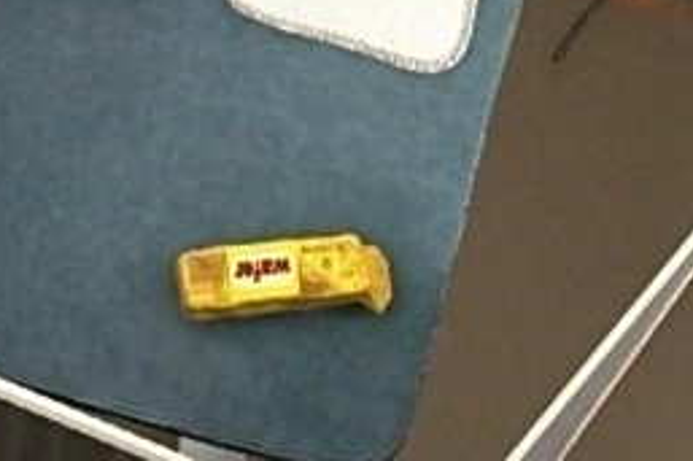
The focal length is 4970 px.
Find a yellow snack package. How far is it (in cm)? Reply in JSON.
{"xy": [246, 279], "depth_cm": 441.1}
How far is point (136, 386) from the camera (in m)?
4.414
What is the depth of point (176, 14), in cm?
453.9
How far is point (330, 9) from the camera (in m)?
4.550
